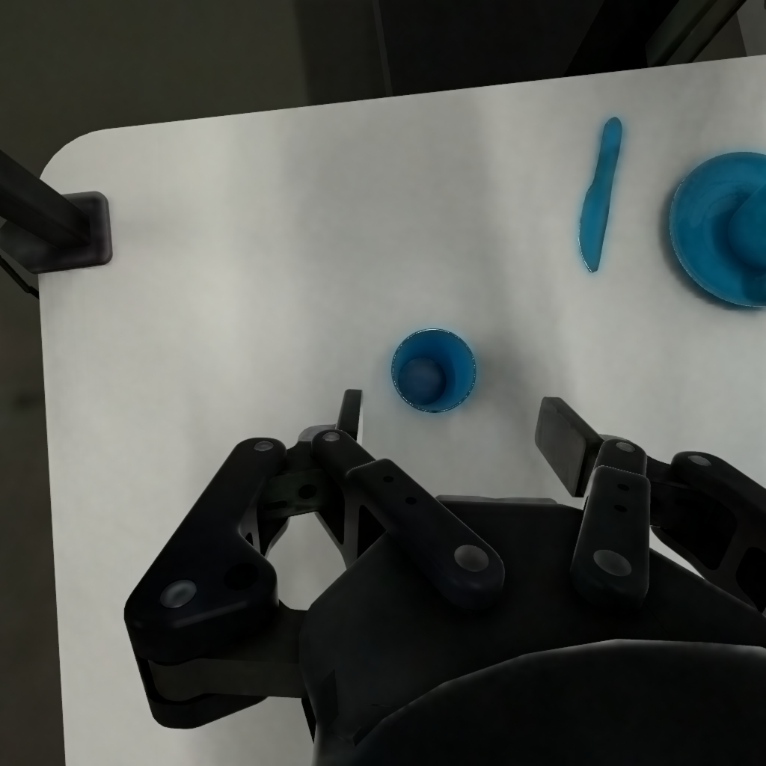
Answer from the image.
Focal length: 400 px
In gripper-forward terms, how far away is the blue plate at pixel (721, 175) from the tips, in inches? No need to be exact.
Roughly 5 inches.
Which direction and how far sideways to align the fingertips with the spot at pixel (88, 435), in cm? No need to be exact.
20 centimetres to the left, more or less.
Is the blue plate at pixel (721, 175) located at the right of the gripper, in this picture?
yep
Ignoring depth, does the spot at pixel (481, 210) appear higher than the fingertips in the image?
Yep.
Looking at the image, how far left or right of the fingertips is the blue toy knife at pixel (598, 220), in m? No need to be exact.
0.11 metres to the right, roughly.
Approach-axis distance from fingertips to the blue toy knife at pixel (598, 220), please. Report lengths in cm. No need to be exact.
Approximately 12 centimetres.
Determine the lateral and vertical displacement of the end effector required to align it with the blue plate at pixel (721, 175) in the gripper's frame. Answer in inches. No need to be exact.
The alignment correction needed for the blue plate at pixel (721, 175) in the gripper's frame is 7 inches to the right and 4 inches up.
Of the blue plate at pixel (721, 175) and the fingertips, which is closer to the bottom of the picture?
The fingertips are closer to the bottom edge than the blue plate at pixel (721, 175).
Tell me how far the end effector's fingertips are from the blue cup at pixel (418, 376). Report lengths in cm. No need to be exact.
The fingertips are 7 centimetres from the blue cup at pixel (418, 376).
